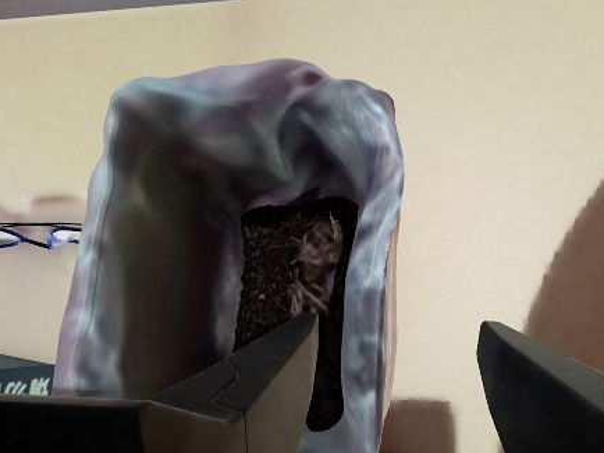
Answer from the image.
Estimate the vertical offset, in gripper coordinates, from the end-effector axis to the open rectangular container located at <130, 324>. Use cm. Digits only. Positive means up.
-1.4

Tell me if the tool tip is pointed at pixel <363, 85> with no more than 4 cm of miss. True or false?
false

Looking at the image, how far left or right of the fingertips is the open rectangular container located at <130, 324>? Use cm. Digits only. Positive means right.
-8.9

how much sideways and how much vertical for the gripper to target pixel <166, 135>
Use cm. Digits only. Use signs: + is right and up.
-8.0, +4.6

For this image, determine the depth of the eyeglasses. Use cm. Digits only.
31.1

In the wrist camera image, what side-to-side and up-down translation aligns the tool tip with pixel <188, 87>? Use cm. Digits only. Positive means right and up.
-6.6, +6.2

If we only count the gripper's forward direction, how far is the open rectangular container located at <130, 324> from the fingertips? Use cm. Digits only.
3.2

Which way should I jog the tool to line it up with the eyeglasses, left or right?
left

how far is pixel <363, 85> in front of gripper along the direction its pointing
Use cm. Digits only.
4.4

